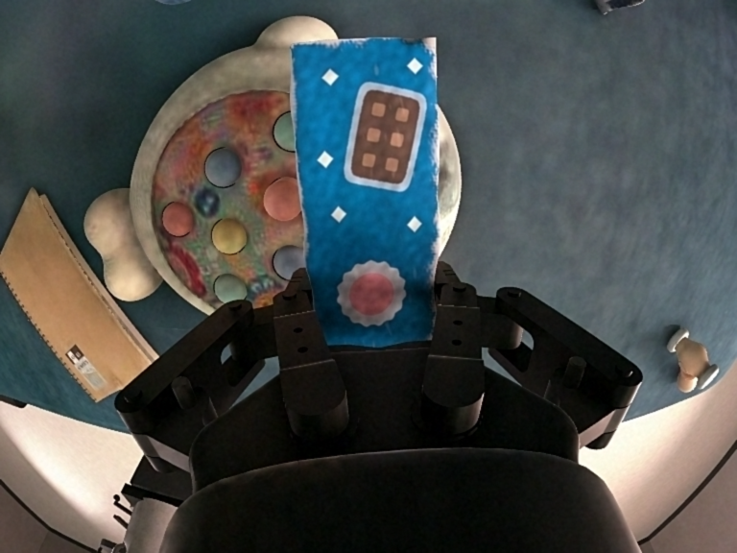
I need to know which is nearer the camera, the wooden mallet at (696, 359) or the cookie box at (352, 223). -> the cookie box
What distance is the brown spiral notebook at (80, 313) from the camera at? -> about 25.8 cm
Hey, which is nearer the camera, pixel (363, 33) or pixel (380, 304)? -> pixel (380, 304)
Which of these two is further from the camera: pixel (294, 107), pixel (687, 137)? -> pixel (687, 137)
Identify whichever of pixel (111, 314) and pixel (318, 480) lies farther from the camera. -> pixel (111, 314)
